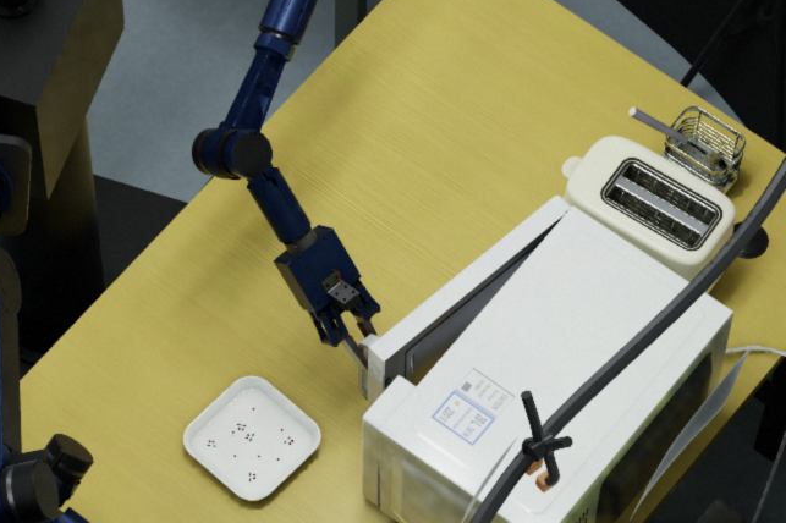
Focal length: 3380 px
Work out how far the white square dish located at (229, 444) is from the utensil located at (719, 161). Measure in metres. Roughly is fine. Just the number. 0.8
i need the depth for the white square dish
Measure in metres. Roughly is fine. Just the number. 4.6
Is the white square dish small enough across to fit a 0.07 meters opening? (Y/N) N
Report the depth value at the utensil. Measure in metres. Roughly is fine. Just the number. 4.8
